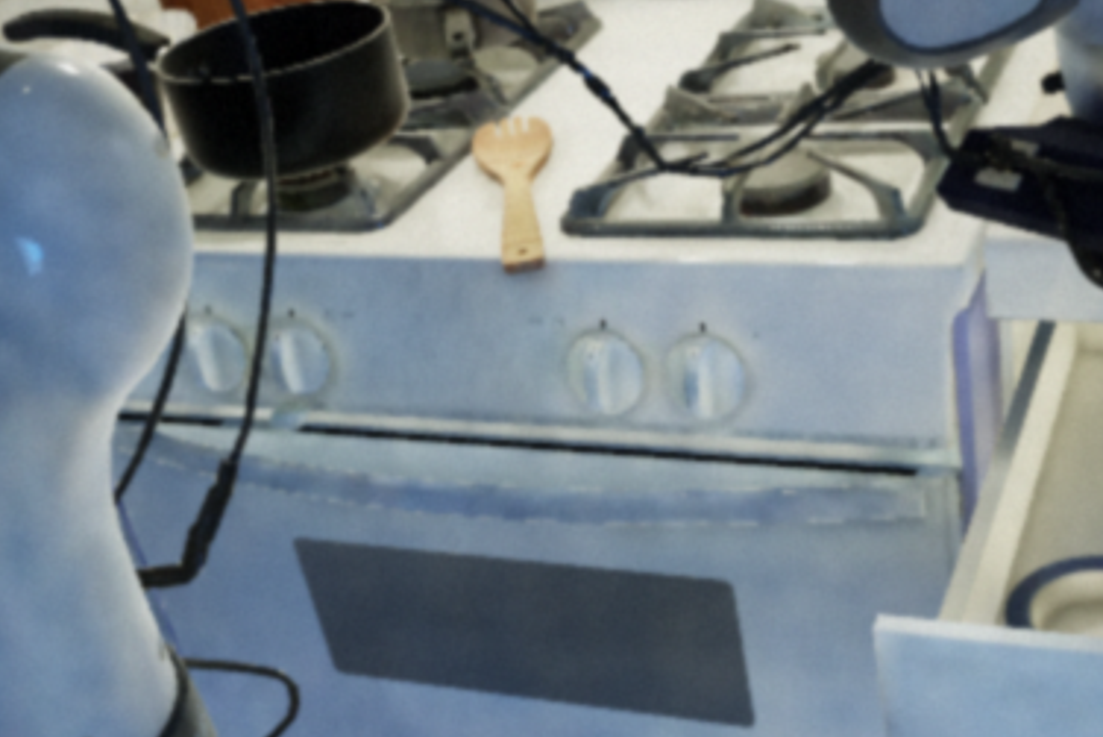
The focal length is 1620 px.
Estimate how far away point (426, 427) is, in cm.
124.4
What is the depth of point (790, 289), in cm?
105.6
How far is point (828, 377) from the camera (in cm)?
107.2
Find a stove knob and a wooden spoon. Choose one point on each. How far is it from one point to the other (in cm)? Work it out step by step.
Stove knob: pixel (203, 356), depth ≈ 122.4 cm
Wooden spoon: pixel (529, 253), depth ≈ 111.3 cm
Gap across the image ≈ 26.4 cm
Depth gap = 122.4 − 111.3 = 11.1 cm
Distance = √(gap across the image² + depth gap²) = √(26.4² + 11.1²) = 28.6 cm
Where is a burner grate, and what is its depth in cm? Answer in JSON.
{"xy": [632, 162], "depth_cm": 123.7}
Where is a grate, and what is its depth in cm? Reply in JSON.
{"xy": [714, 66], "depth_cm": 133.0}
